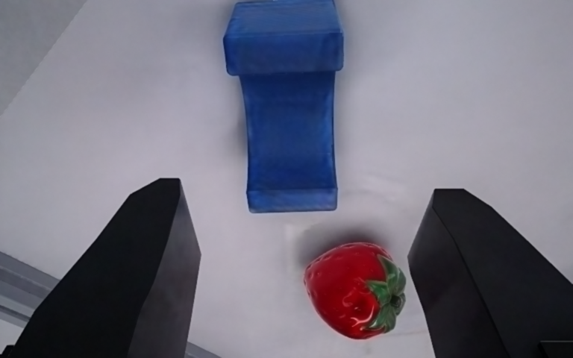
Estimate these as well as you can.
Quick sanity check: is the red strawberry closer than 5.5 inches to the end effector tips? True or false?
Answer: True.
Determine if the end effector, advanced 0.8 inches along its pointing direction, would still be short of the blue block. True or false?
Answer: True.
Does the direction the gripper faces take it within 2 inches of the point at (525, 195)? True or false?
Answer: False.
